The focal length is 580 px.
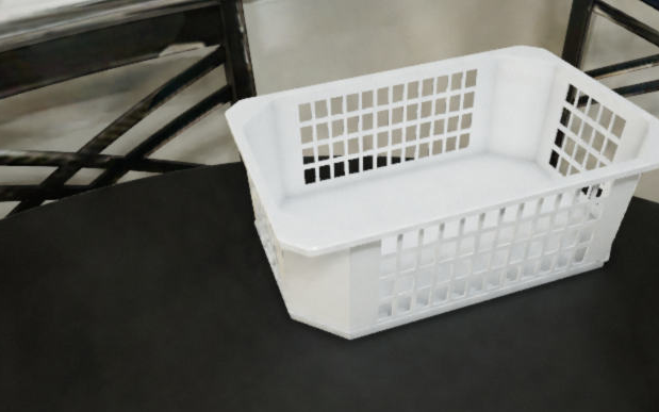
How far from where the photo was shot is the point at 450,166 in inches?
21.93

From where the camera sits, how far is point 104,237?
496 millimetres

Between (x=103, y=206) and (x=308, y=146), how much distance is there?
0.199 metres

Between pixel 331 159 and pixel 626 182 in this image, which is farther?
pixel 331 159

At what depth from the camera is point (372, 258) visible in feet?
1.168

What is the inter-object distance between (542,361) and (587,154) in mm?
191

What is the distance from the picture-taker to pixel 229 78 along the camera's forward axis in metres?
0.713

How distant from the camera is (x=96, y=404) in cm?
36.6

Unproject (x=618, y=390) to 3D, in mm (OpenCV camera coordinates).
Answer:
(178, 114, 364)

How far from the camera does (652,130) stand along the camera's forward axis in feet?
1.338

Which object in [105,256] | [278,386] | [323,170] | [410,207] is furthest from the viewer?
[323,170]

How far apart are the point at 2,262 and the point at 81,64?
0.822 feet

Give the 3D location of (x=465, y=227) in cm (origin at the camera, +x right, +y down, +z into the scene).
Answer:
(11.3, 1.8, 48.7)

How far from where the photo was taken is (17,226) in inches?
20.18

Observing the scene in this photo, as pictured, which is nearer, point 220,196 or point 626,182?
point 626,182

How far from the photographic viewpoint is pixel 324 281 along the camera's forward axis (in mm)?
374
